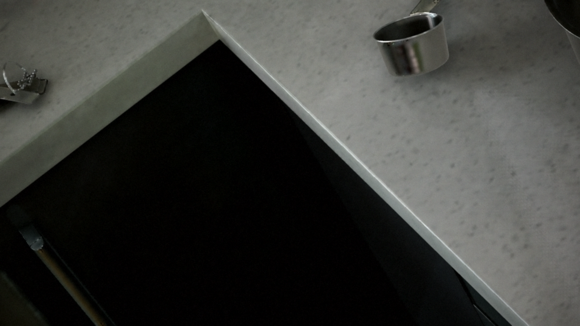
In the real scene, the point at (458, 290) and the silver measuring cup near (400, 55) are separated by 0.24 m, point to point.
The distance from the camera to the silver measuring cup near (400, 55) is 1.23 m.
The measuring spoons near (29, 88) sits 1.43 m from the camera.
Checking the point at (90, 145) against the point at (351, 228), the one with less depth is the point at (90, 145).
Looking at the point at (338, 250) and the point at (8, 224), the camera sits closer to the point at (8, 224).
